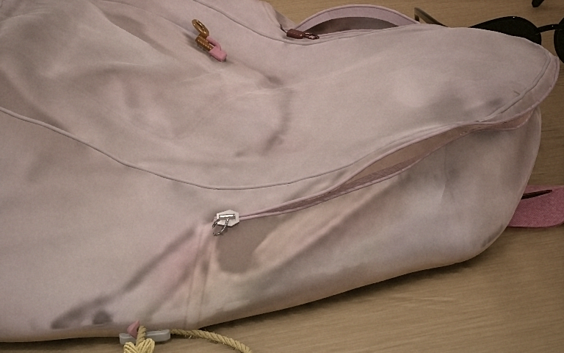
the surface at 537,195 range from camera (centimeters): 122.5
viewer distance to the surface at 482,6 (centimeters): 153.6
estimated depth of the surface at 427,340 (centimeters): 107.0
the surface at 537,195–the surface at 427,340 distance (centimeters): 19.6
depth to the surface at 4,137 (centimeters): 109.7
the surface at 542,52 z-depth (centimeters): 122.3
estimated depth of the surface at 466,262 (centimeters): 114.9
